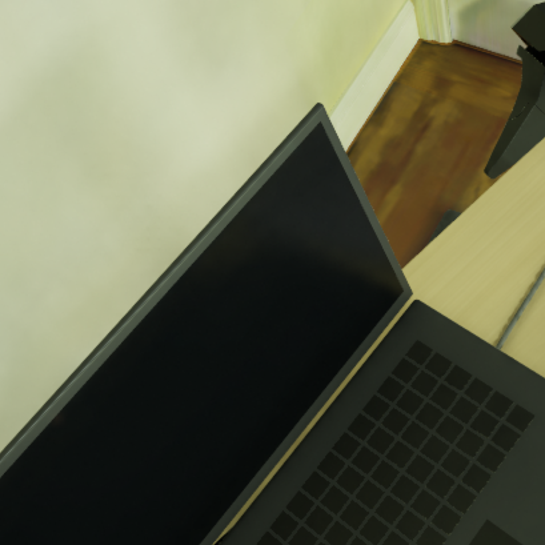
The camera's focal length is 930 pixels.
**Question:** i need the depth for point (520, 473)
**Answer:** ~66.9cm

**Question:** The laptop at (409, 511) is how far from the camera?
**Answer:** ~67.7cm

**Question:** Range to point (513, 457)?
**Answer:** ~67.5cm

